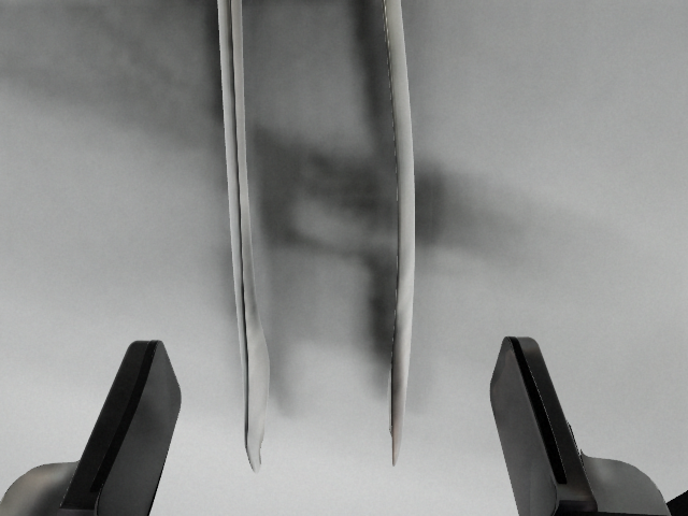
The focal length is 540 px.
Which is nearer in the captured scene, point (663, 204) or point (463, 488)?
point (663, 204)

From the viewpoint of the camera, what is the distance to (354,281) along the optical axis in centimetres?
18.7

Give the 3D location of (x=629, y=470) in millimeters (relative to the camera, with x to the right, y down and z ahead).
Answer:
(50, 37, 95)

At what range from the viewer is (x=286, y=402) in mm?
234

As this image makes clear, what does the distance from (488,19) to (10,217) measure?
15.2 centimetres

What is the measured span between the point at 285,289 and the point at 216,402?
76 millimetres

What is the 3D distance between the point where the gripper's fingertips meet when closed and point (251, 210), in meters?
0.06

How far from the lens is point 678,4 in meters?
0.13

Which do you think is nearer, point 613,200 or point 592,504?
point 592,504

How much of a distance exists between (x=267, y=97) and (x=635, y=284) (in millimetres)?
138

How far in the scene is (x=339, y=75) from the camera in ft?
0.46

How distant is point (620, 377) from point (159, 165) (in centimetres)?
19.2

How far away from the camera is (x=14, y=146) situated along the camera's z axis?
0.508 ft

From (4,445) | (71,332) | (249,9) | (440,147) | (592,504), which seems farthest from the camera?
(4,445)

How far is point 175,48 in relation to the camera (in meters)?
0.14

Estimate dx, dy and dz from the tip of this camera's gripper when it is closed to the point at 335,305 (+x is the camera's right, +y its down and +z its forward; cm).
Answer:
(-0.1, -0.2, 6.7)

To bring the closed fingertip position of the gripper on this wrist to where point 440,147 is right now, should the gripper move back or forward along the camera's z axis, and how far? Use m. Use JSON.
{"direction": "forward", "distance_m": 0.026}

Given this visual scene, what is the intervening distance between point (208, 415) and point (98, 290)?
80 mm

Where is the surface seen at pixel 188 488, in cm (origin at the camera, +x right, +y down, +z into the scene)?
(-8.1, 12.0, 28.4)

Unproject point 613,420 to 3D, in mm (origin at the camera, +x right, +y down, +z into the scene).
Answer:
(119, 72, 240)

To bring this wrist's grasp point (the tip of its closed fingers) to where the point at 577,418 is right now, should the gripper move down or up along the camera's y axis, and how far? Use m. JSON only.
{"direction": "down", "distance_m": 0.052}

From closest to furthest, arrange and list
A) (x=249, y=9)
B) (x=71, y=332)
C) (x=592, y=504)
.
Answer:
(x=592, y=504) < (x=249, y=9) < (x=71, y=332)

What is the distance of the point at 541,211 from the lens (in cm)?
16.8

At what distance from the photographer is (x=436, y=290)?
19.0 cm

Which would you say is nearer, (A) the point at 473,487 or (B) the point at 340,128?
(B) the point at 340,128

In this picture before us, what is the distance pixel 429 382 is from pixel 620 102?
12.7 centimetres

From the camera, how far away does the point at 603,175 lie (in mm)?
159
